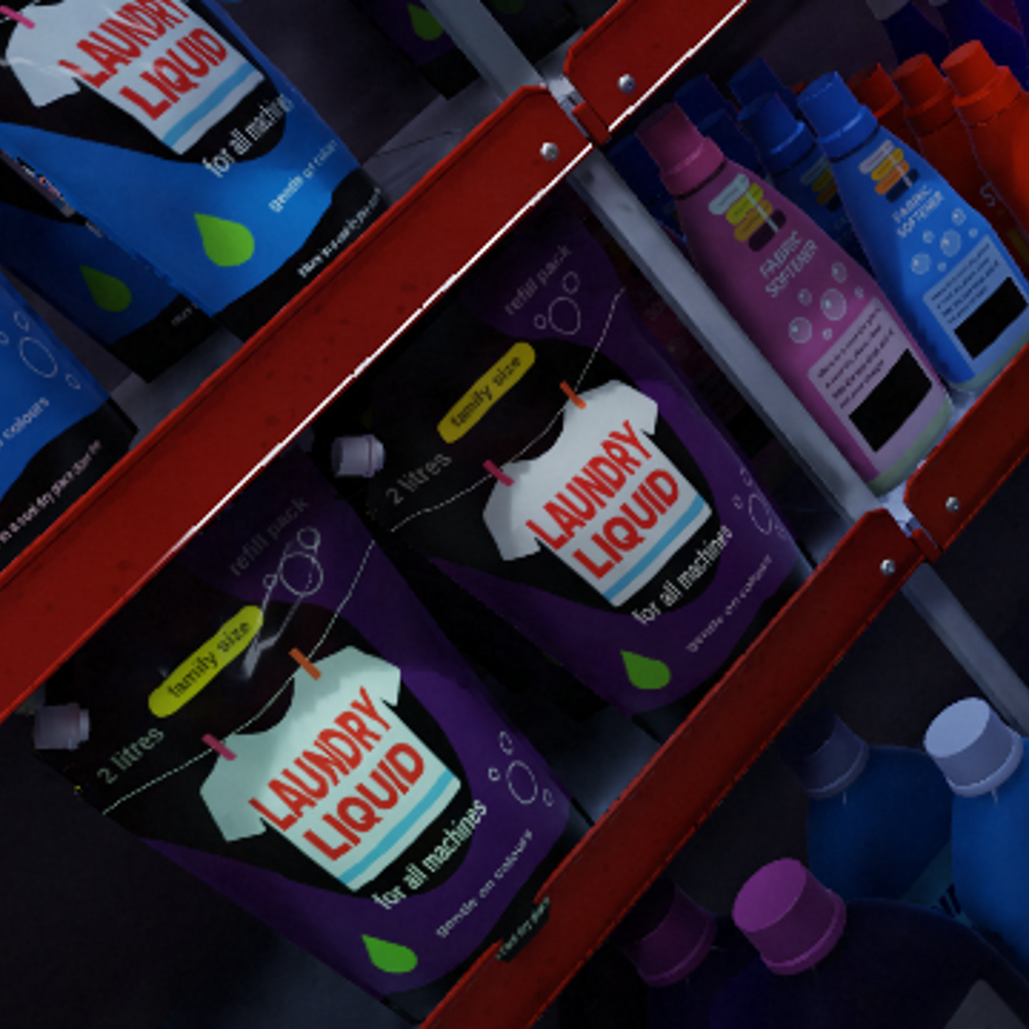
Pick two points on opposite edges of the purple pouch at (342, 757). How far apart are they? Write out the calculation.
Real size ≈ 17.4 cm
Edge pixels: (209, 885), (456, 650)
Size in the image = √((456 − 209)² + (885 − 650)²) = 341 px
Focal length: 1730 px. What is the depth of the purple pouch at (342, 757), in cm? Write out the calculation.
Depth = focal length × real size ÷ size in the image = 1730 × 17.4 ÷ 341 = 88.3 cm
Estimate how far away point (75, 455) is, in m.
0.872
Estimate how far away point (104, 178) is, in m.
0.852
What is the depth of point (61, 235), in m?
0.975
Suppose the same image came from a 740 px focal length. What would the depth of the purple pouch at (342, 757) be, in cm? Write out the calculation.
Depth = focal length × real size ÷ size in the image = 740 × 17.4 ÷ 341 = 37.8 cm
